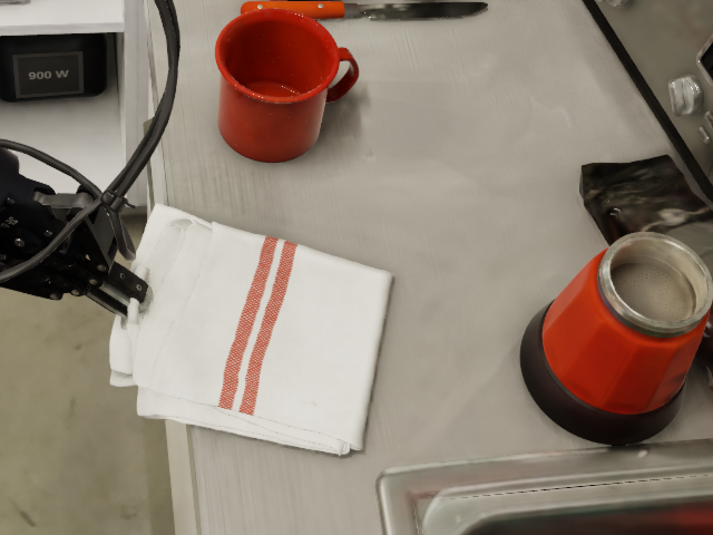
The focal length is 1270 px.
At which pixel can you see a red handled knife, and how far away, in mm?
(441, 11), 1068 mm

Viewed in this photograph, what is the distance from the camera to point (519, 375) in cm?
89.1

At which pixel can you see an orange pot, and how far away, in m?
(565,342), 0.843 m

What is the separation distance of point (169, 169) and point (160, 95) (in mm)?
73

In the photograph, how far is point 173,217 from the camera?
907 mm

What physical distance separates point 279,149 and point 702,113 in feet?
1.046

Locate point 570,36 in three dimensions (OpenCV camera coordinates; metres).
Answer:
(0.181, -0.196, 1.080)

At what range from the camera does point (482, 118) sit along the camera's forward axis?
101.5cm

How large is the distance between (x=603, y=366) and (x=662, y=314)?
50 mm

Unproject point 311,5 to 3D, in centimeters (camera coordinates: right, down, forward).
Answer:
(-3.7, -21.7, 104.3)

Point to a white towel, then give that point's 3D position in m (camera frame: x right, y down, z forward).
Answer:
(235, 356), at (-0.082, 0.060, 0.859)

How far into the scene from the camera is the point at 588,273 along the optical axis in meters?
0.821

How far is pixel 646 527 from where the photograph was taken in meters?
0.886

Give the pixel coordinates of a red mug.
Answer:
(276, 95)

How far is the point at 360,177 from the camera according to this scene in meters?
0.966

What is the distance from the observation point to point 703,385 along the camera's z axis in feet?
2.980

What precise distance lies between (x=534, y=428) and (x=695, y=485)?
0.112 metres

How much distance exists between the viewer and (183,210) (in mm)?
926
